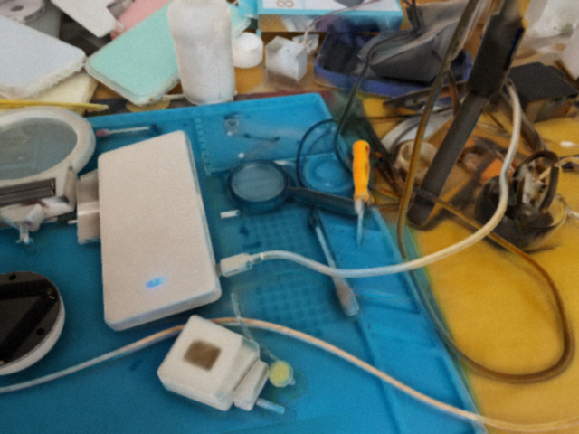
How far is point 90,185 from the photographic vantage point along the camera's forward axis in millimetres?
368

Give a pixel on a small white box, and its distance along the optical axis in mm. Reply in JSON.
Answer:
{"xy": [284, 61], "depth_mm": 482}

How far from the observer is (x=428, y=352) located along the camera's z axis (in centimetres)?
29.7

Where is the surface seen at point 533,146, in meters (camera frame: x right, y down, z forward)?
(0.214, -0.061, 0.394)

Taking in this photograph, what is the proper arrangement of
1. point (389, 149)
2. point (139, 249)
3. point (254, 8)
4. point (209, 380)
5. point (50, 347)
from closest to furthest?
point (209, 380) < point (50, 347) < point (139, 249) < point (389, 149) < point (254, 8)

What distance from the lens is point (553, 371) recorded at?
0.29 metres

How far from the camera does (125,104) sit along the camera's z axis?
46.1cm

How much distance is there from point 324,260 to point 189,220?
10.5 cm

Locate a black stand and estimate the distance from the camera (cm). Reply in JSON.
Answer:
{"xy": [506, 23], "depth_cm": 32.1}

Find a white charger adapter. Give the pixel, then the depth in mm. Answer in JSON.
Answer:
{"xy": [202, 354], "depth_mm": 264}

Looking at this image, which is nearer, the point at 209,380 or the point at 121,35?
the point at 209,380

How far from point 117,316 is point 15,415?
0.08 m

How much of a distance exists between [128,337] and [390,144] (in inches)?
11.39

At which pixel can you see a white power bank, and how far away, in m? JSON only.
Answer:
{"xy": [140, 231], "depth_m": 0.323}

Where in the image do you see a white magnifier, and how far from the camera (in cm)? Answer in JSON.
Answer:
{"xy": [40, 129], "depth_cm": 40.4}

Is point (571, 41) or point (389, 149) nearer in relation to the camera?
point (389, 149)

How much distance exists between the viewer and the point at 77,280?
32.2 centimetres

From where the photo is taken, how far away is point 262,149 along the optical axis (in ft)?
1.38

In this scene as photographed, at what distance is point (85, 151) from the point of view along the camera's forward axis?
1.246ft

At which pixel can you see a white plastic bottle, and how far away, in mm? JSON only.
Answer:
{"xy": [213, 72], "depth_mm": 430}

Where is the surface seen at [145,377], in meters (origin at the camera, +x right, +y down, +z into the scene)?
(-0.090, 0.100, 0.280)

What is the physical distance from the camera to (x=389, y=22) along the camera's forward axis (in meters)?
0.53

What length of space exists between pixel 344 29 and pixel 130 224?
1.178 ft
